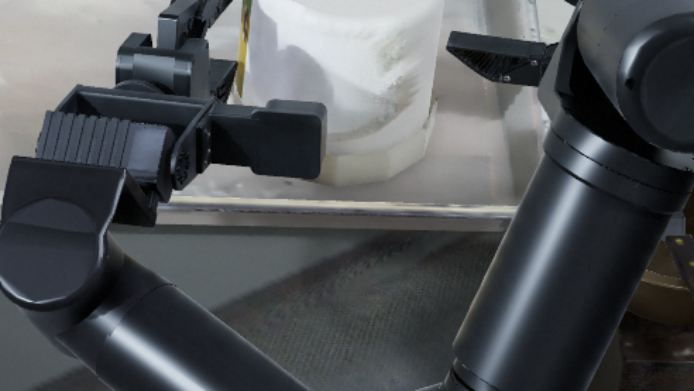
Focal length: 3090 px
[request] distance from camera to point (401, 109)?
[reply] 2.26 meters
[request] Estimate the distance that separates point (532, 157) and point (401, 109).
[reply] 0.11 meters
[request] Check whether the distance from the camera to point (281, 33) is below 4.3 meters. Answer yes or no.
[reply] yes
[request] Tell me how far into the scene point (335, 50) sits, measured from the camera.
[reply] 2.20 meters
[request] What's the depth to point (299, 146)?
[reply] 2.05 meters
